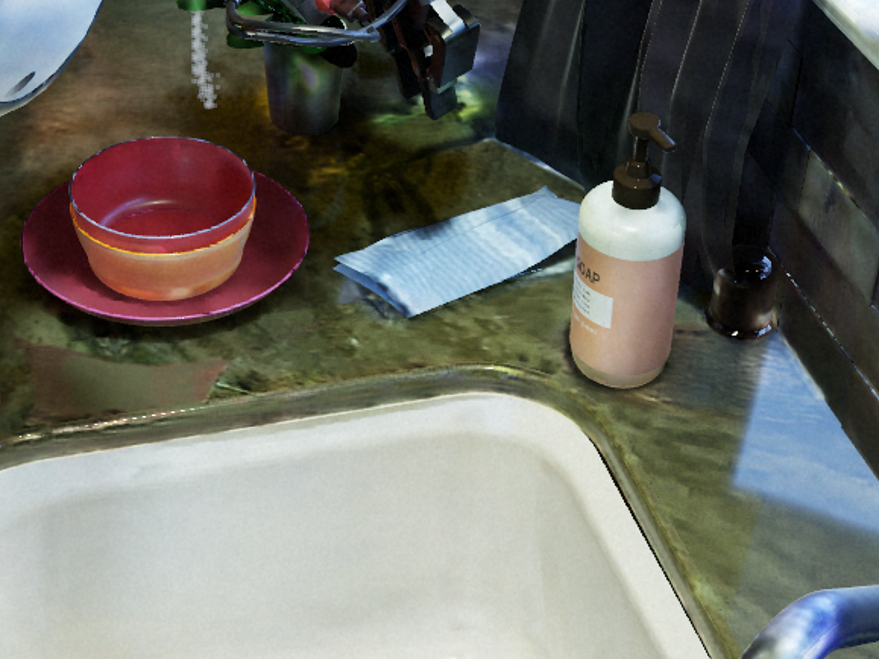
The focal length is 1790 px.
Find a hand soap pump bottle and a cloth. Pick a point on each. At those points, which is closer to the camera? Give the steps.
Hand soap pump bottle: pixel (618, 239), depth ≈ 107.0 cm
Cloth: pixel (519, 242), depth ≈ 123.7 cm
Comparison: 107.0 < 123.7
Answer: hand soap pump bottle
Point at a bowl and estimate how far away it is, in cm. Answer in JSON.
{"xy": [134, 280], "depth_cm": 114.5}
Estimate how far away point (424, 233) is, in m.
1.251
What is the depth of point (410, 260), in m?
1.218
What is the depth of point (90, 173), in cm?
119.0
